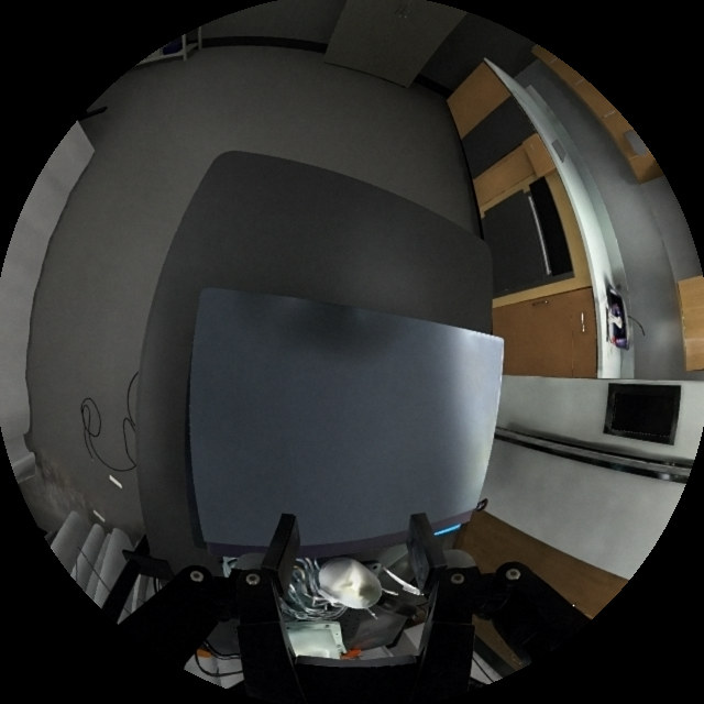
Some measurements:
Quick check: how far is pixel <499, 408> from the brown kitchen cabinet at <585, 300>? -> The 3D distance between pixel <499, 408> and the brown kitchen cabinet at <585, 300> comes to 774 millimeters.
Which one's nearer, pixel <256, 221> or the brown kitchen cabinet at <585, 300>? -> Comparing pixel <256, 221> with the brown kitchen cabinet at <585, 300>, the nearer to the camera is pixel <256, 221>.
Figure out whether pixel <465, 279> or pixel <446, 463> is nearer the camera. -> Between pixel <446, 463> and pixel <465, 279>, the lens is nearest to pixel <446, 463>.
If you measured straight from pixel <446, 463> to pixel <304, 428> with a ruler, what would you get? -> The segment joining pixel <446, 463> and pixel <304, 428> has a length of 167 millimeters.
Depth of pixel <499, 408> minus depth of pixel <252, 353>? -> The additional distance from the camera to pixel <499, 408>, beyond pixel <252, 353>, is 1038 millimeters.
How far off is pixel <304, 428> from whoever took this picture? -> The distance from the camera to pixel <304, 428> is 197 millimeters.
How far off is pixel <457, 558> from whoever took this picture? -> The camera depth at pixel <457, 558> is 65 millimeters.
